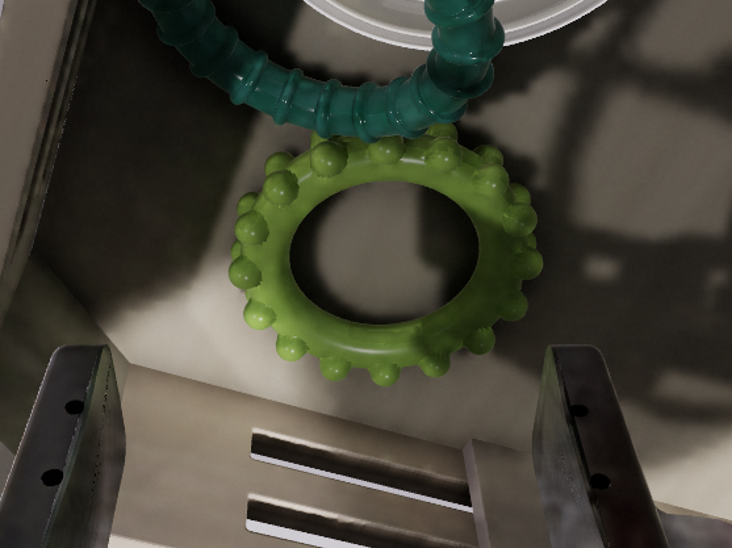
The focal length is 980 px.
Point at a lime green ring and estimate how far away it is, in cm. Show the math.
Location: (338, 346)
Opposite edges: (230, 264), (536, 248)
Apparent size = √((536 - 230)² + (264 - 248)²) = 306 px
Actual size ≈ 6.5 cm
Distance = focal length · actual size / apparent size = 980 · 6.5 / 306 = 20.8 cm
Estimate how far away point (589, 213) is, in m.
0.217
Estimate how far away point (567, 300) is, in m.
0.231
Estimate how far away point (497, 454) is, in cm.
25.6
